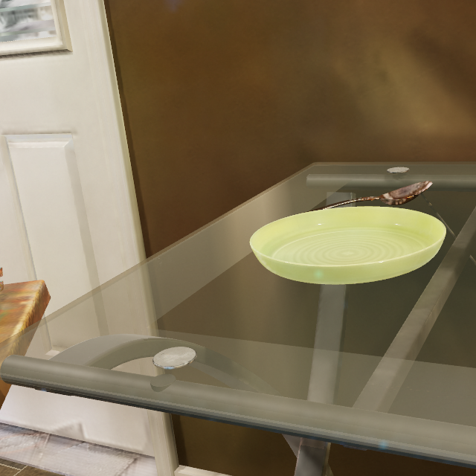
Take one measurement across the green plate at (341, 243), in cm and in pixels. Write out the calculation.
True span ~ 18.5 cm
Edge pixels: (249, 245), (441, 245)
Span in pixels = 441 - 249 = 192 px
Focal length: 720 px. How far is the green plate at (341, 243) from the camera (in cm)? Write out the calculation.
Distance from the camera = focal length * true span / span in pixels = 720 * 18.5 / 192 = 69.4 cm
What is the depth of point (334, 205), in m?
0.833
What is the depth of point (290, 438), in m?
1.071
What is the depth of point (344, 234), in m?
0.754
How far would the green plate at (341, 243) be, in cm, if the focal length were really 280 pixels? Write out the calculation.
Distance from the camera = focal length * true span / span in pixels = 280 * 18.5 / 192 = 27.0 cm
